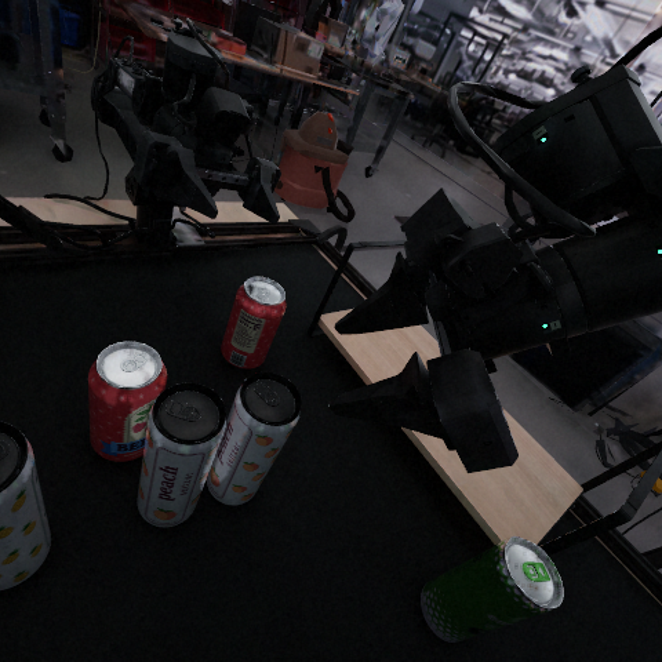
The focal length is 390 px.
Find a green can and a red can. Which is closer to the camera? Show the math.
Green can: pixel (488, 577), depth: about 32.2 cm
Red can: pixel (269, 306), depth: about 47.2 cm
Compare the depths: 32.2 < 47.2
Answer: green can
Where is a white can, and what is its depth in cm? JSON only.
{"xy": [251, 433], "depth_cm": 31.5}
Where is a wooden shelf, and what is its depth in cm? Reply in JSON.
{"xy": [515, 493], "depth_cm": 48.9}
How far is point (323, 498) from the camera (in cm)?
44.6
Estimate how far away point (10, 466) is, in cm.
22.9
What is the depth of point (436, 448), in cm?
49.8
